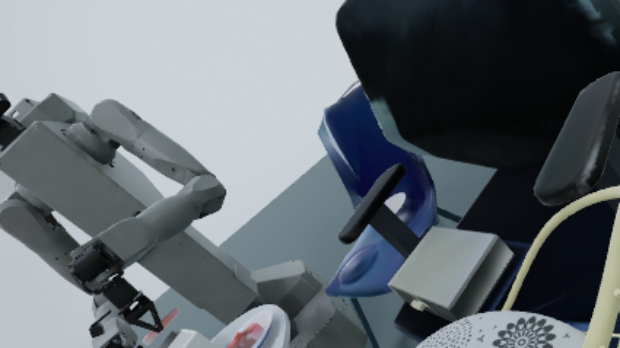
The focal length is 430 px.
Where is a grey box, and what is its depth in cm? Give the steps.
Position in the image: (432, 284)
Edge pixels: (424, 309), (480, 231)
Span in pixels = sqrt((480 - 424)^2 + (309 - 231)^2) = 96 px
Real span ≈ 20.2 cm
Distance = focal length * real span / span in pixels = 430 * 20.2 / 96 = 90.5 cm
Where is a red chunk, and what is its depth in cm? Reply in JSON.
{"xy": [247, 341], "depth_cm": 81.2}
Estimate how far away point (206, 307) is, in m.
1.566
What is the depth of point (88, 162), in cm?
131.7
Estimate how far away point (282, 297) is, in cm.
181.3
